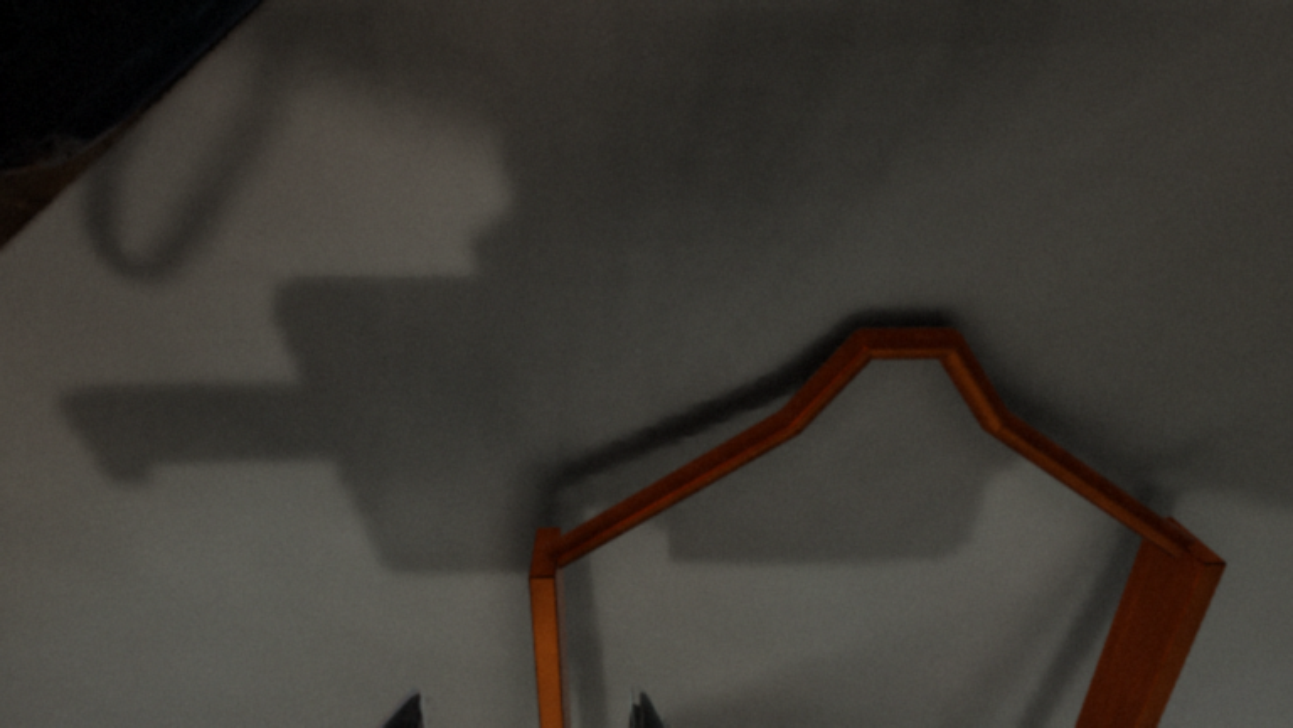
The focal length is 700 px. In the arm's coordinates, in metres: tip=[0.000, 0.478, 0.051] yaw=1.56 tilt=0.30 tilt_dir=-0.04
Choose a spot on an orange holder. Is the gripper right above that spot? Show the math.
Orange holder: pixel (1157, 610)
Where the gripper would land: (536, 652)
Error right in the image: about 0.101 m
Error up in the image: about -0.001 m
Image right, in the arm's axes = (cos(yaw), sin(yaw)) = (cos(1.56), sin(1.56)) = (0.011, 1.000)
Image up, in the arm's axes = (-sin(yaw), cos(yaw)) = (-1.000, 0.011)
Move = error right * image right + error up * image up = 0.101 * (0.011, 1.000) + (-0.001) * (-1.000, 0.011) = (0.002, 0.101) m
Target = tip + move = (0.000, 0.478) + (0.002, 0.101) = (0.002, 0.579) m
Length of the move = sqrt(0.002^2 + 0.101^2) = 0.101 m
Lined up (within 0.02 m)? 0.101 >= 0.02, so no
